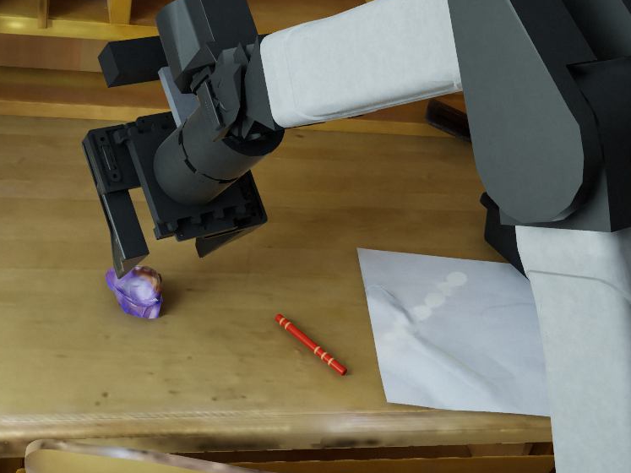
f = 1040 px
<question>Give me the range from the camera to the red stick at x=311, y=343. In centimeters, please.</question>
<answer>89.2 cm</answer>
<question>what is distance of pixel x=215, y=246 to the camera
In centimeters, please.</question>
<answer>85.9 cm</answer>
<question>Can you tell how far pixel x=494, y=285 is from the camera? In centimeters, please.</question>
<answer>102.0 cm</answer>
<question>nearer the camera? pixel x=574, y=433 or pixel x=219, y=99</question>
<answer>pixel x=574, y=433</answer>
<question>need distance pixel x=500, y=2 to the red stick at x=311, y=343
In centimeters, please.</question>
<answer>50.4 cm</answer>
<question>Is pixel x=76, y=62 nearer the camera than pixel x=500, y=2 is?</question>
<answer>no</answer>
